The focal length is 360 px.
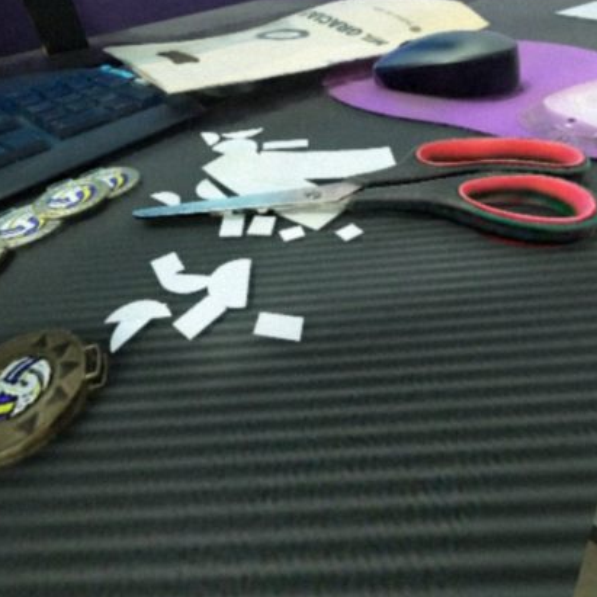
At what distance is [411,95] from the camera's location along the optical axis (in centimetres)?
23.3

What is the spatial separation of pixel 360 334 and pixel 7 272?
5.34 inches

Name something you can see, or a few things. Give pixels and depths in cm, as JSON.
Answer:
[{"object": "silver medal", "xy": [55, 201], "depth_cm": 16.0}, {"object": "cream shopping bag", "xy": [276, 53], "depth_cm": 25.4}]

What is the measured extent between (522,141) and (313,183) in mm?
91

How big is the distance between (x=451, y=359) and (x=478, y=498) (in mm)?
32

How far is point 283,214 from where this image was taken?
0.147 metres

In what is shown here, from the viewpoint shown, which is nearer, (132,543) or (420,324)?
(132,543)

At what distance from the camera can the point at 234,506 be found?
0.267ft

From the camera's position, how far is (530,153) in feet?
0.519

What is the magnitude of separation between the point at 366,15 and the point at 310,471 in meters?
0.375

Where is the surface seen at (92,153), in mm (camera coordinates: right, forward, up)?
(-119, 190, 85)

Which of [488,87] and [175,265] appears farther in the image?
[488,87]

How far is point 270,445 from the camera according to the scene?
0.292ft

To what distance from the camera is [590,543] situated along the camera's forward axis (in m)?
0.781

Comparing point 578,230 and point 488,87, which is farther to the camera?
point 488,87

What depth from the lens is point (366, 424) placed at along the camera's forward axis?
0.301 feet

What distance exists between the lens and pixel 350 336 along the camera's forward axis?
0.108 metres

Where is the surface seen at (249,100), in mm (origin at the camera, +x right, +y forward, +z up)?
(-39, 255, 152)
